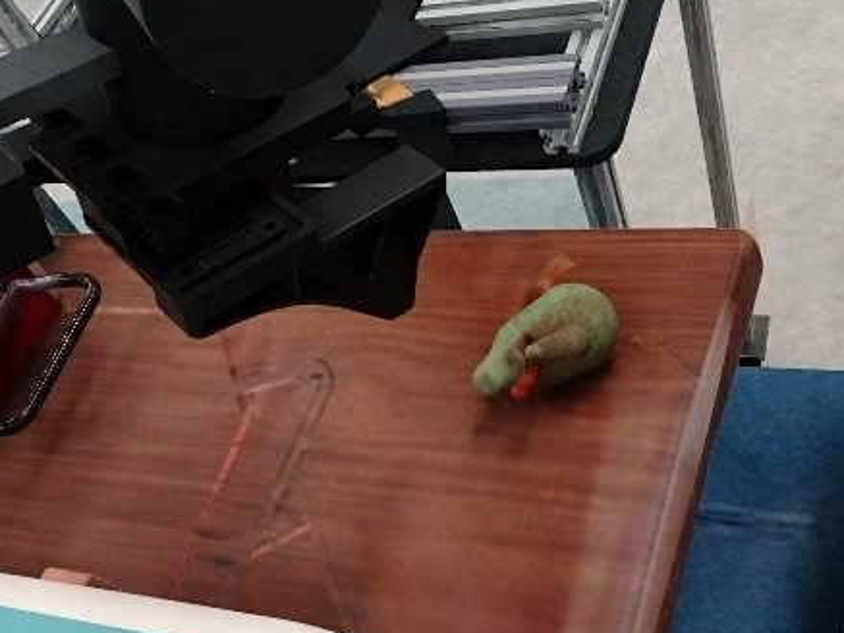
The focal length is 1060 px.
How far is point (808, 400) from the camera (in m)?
0.658
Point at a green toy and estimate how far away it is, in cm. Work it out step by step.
Position in the image: (543, 357)
Edge pixels: (484, 395), (610, 301)
Size in pixels = sqrt((610 - 484)**2 + (395 - 301)**2) = 157 px
Real size ~ 6.8 cm
Depth = focal length * real size / size in pixels = 1060 * 6.8 / 157 = 45.9 cm
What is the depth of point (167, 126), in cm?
31.4
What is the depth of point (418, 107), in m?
0.595
